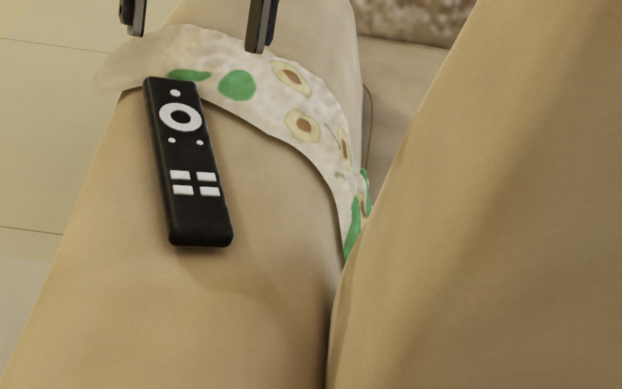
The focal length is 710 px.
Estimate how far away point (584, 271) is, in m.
0.25
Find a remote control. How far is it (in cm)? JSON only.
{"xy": [210, 218], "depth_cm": 45.5}
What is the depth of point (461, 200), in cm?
25.7
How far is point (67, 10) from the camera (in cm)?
181.6
